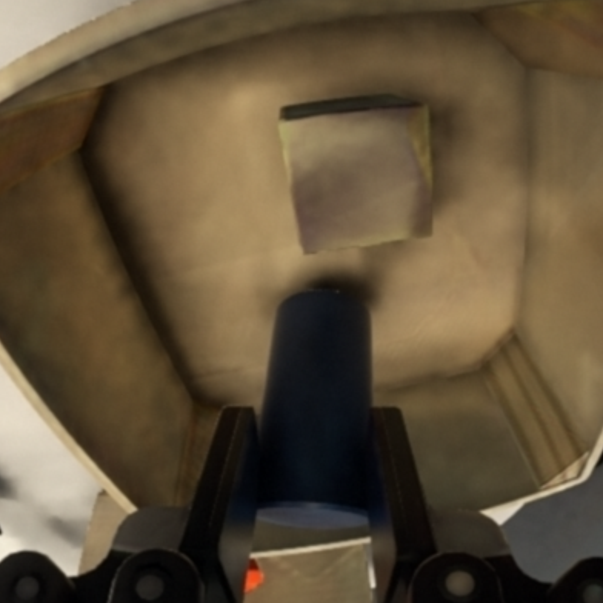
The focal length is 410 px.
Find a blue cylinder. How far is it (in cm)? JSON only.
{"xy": [309, 433], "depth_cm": 8.6}
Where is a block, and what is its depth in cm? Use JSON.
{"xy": [377, 188], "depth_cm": 7.9}
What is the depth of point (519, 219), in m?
0.114
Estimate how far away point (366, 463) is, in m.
0.086
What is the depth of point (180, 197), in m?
0.103
